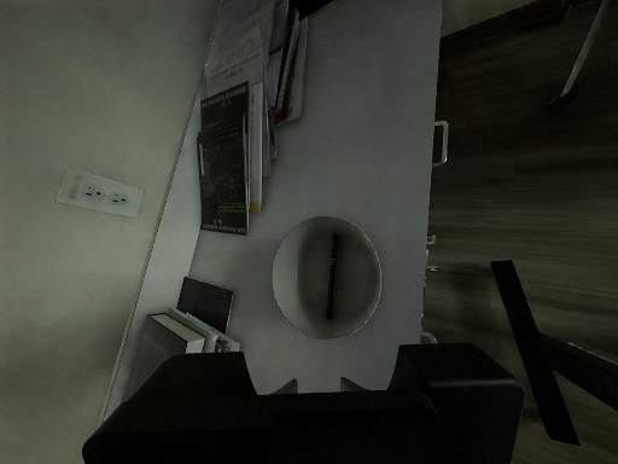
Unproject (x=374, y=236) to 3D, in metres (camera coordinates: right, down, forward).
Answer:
(0.108, 0.007, 0.299)

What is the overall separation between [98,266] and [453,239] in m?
1.314

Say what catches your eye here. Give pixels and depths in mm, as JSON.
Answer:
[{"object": "thin book", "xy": [175, 312], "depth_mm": 454}, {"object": "dark grey rod", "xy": [330, 307], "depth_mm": 284}, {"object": "white bowl", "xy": [302, 295], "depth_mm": 322}]

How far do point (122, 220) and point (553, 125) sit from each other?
168.5cm

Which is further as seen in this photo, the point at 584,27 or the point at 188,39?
the point at 584,27

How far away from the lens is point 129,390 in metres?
0.405

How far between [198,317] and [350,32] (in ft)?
2.527

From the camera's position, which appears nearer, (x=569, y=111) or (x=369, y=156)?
(x=369, y=156)

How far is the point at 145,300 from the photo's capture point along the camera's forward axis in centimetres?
45.0

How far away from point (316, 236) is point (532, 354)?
939 millimetres

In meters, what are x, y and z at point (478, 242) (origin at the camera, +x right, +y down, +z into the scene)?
(0.825, 0.050, 0.888)

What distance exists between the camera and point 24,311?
1.054 ft

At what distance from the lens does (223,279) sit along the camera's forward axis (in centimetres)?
45.4

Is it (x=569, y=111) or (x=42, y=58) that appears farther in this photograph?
(x=569, y=111)

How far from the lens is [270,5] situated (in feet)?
1.492

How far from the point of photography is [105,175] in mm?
394

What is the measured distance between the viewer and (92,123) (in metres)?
0.373

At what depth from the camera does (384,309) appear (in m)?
0.270
